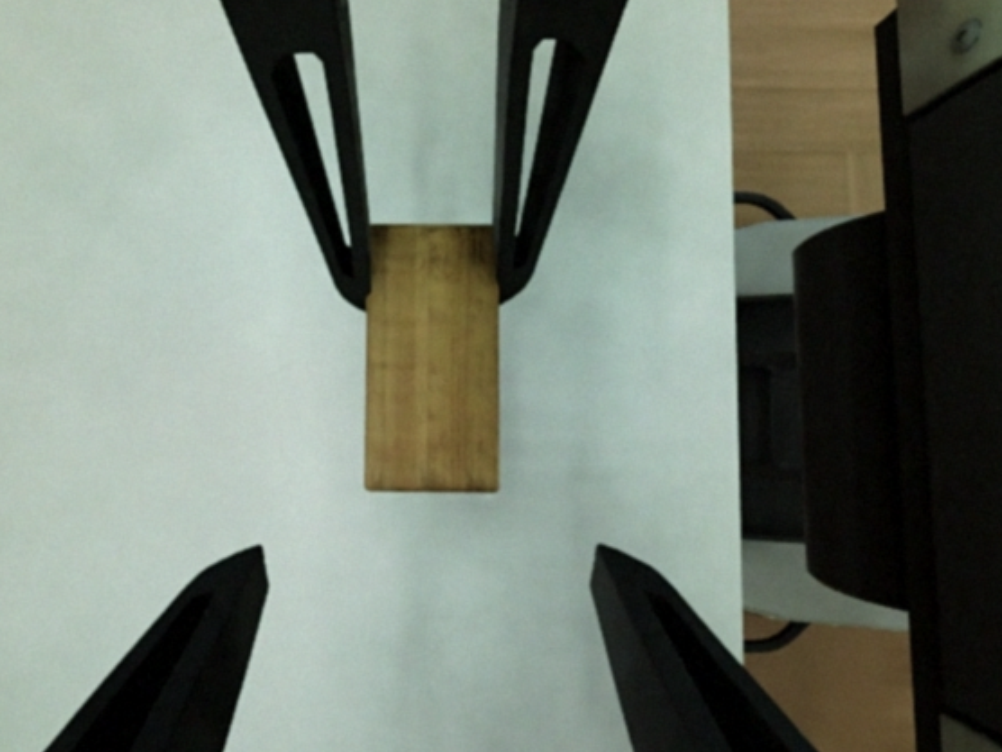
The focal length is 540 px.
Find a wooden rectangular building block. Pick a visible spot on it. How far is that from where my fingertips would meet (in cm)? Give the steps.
Where the fingertips would meet: at (429, 581), depth ≈ 8.3 cm
Wooden rectangular building block: at (451, 430), depth ≈ 11.8 cm
Forward = object depth - fingertip depth = 11.8 - 8.3 = 3.5 cm
Right of the fingertips ≈ 0.5 cm
Down from the fingertips ≈ -2.0 cm
Total distance = sqrt(forward^2 + right^2 + down^2) = sqrt(3.5^2 + 0.5^2 + (-2.0)^2) = 4.1 cm
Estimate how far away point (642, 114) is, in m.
0.21
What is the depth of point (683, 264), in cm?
20.6
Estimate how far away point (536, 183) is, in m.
0.11
